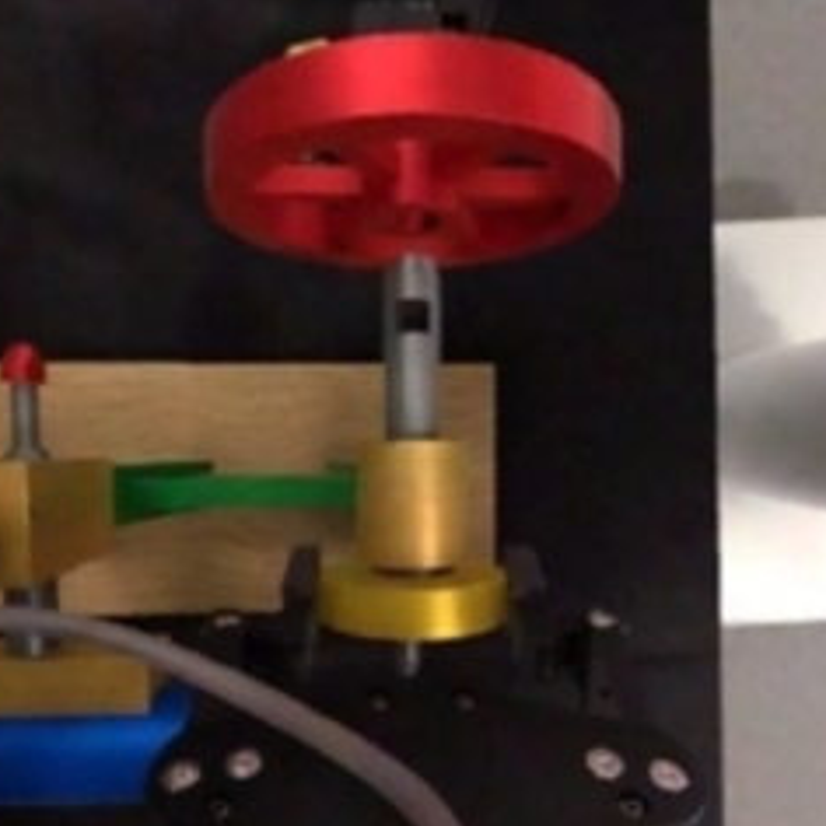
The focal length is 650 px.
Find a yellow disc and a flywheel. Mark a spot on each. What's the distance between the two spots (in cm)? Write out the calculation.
Yellow disc: pixel (477, 603), depth ~ 14.8 cm
Flywheel: pixel (435, 159), depth ~ 15.0 cm
Offset across the image ~ 10.2 cm
Depth offset = 15.0 - 14.8 = 0.2 cm
Distance = sqrt(offset across the image**2 + depth offset**2) = sqrt(10.2**2 + 0.2**2) = 10.2 cm
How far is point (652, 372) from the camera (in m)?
0.272
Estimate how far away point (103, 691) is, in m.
0.155
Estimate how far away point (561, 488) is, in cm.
27.1
